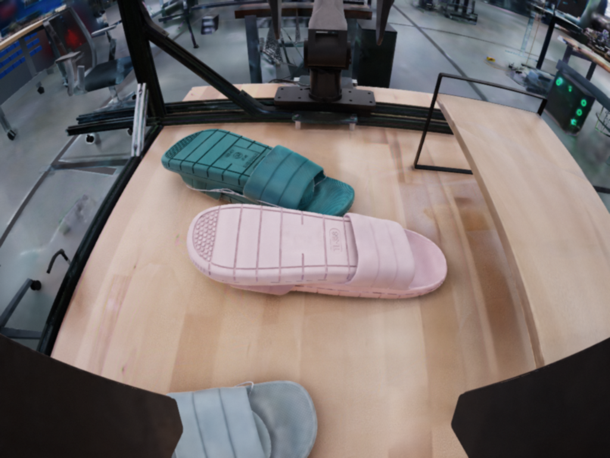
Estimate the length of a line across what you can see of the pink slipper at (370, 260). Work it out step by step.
Physical span ≈ 9.6 cm
Edges: (367, 297), (375, 217)
Span in the image = √((375 − 367)² + (297 − 217)²) = 80 px
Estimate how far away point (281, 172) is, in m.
0.418
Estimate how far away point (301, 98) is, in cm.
58.1
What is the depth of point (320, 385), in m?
0.303
